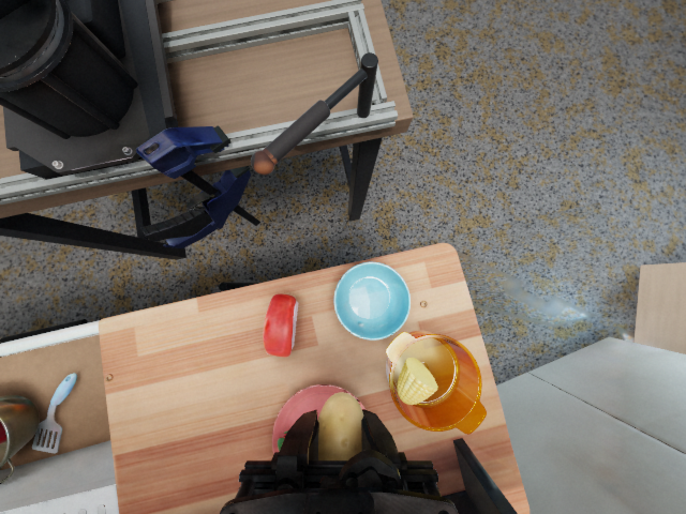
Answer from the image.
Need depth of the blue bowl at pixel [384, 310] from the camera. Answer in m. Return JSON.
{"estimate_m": 0.245}

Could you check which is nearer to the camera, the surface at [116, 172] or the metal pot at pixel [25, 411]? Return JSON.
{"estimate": "surface at [116, 172]"}

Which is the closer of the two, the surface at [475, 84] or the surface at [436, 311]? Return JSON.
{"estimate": "surface at [436, 311]"}

